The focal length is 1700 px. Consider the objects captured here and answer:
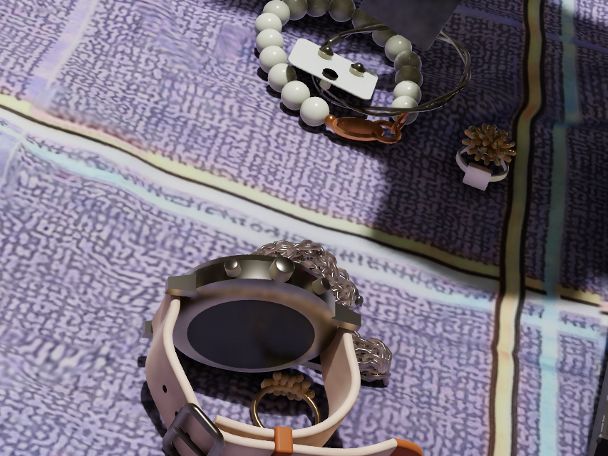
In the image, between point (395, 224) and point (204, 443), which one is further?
point (395, 224)

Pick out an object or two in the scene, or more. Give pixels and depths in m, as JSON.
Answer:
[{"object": "wristwatch", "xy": [284, 298], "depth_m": 0.423}, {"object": "beaded bracelet", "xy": [267, 38], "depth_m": 0.572}, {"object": "gold cluster earring", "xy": [480, 140], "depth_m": 0.562}, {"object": "gold ring", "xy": [277, 387], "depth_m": 0.446}, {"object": "silver ring", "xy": [478, 174], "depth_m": 0.550}, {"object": "earring card", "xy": [358, 81], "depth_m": 0.563}]

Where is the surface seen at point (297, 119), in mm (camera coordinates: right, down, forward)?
(-2, -35, 555)

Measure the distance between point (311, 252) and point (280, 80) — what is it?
0.079 metres

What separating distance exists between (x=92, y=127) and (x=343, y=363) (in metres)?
0.129

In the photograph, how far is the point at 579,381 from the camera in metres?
0.491

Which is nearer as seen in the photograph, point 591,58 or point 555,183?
point 555,183

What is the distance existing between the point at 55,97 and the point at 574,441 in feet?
0.616

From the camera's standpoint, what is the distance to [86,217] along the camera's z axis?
0.485 m

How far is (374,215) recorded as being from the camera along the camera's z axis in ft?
1.729

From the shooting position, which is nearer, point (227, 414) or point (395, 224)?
point (227, 414)

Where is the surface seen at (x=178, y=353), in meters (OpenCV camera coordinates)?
(-0.033, 0.033, 0.451)

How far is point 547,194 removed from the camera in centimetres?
56.2

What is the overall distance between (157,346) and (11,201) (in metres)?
0.084

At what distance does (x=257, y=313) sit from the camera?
427mm

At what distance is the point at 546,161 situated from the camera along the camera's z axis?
57.5 centimetres

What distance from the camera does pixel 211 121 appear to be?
0.541 metres

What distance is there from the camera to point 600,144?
592 millimetres
